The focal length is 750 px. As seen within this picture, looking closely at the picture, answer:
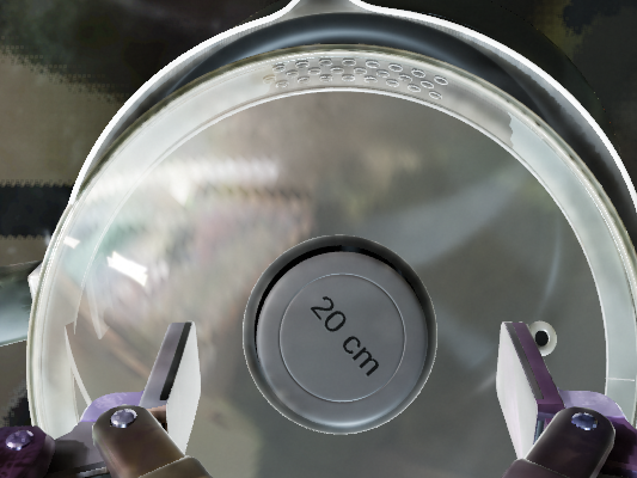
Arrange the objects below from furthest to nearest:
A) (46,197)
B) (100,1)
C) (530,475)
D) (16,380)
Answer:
1. (16,380)
2. (46,197)
3. (100,1)
4. (530,475)

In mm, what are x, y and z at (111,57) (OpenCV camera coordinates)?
(-94, -83, 345)

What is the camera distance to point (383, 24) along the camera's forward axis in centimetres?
31.5

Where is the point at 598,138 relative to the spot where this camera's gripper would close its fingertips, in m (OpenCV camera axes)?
(0.084, -0.059, 0.041)

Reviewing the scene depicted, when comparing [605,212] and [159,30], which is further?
[159,30]

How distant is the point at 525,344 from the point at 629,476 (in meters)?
0.041

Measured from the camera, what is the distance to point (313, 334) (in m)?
0.192

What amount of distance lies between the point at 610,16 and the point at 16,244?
29.9 cm

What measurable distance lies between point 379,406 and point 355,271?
0.035 m

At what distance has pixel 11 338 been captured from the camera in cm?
29.3

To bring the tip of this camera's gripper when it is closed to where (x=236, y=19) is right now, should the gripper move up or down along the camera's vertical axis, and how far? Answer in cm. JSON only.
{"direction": "up", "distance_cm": 12.4}

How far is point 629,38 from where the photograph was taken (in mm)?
334

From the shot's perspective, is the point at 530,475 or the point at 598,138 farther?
the point at 598,138

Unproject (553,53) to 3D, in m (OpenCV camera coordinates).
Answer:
(0.106, -0.084, 0.335)

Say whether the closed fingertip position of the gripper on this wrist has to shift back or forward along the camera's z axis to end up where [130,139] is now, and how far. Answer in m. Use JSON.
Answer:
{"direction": "forward", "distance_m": 0.052}

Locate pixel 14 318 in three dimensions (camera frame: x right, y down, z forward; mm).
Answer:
(-116, 30, 291)

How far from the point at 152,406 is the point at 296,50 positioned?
14.6 centimetres

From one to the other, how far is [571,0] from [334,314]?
0.215 meters

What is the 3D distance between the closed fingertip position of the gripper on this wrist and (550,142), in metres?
0.103

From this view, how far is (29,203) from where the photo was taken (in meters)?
0.365

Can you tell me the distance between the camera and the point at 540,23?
33.3 centimetres

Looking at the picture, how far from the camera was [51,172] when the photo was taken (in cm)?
36.1

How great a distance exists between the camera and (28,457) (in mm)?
140

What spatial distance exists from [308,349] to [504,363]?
49 mm

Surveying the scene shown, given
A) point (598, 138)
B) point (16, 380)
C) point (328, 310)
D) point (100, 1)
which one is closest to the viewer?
point (328, 310)

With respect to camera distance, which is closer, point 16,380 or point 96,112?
point 96,112

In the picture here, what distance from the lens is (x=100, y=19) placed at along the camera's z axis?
0.340m
